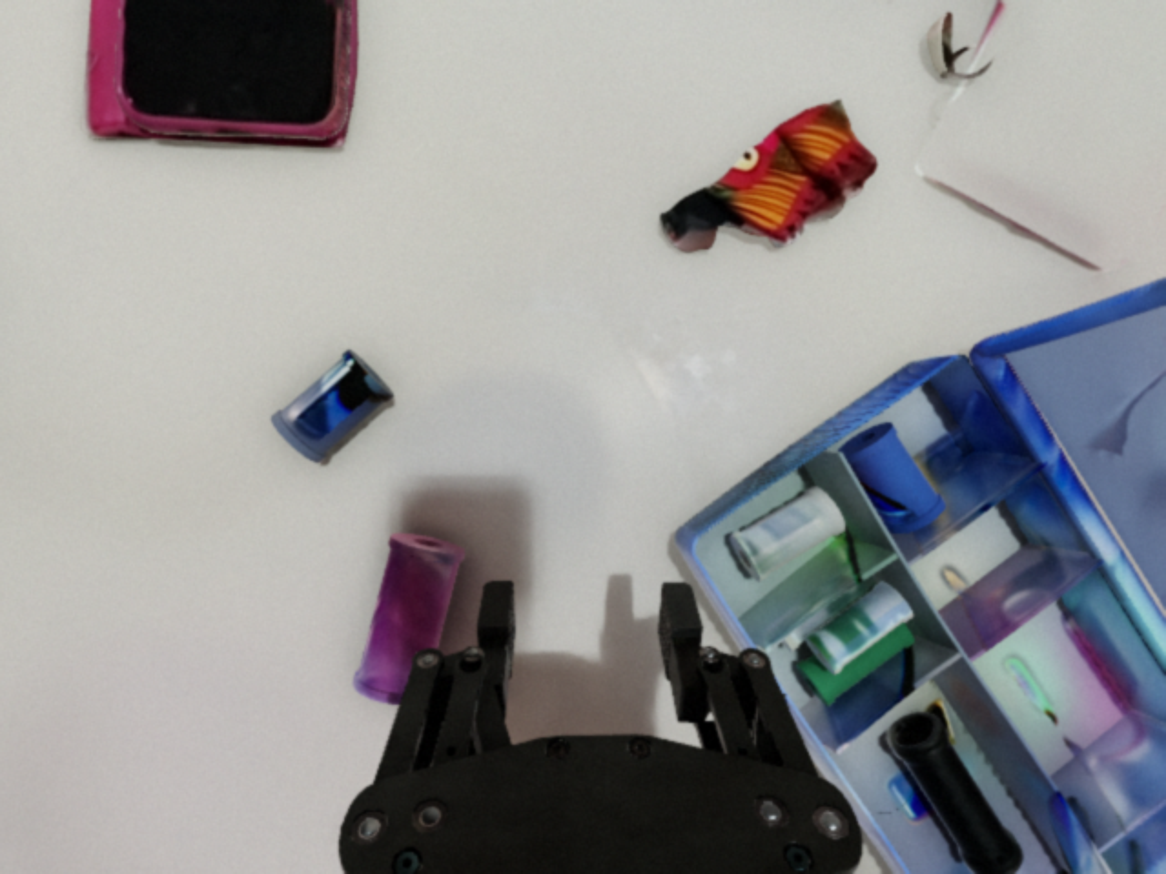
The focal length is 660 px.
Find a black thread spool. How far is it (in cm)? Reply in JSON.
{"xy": [930, 762], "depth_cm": 23.2}
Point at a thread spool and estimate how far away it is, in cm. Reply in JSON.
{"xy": [396, 616], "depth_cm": 21.5}
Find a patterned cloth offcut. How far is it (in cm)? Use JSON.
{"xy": [811, 164], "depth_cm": 24.3}
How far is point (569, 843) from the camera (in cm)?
11.1
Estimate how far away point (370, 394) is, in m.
0.221
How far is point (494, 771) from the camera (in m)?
0.123
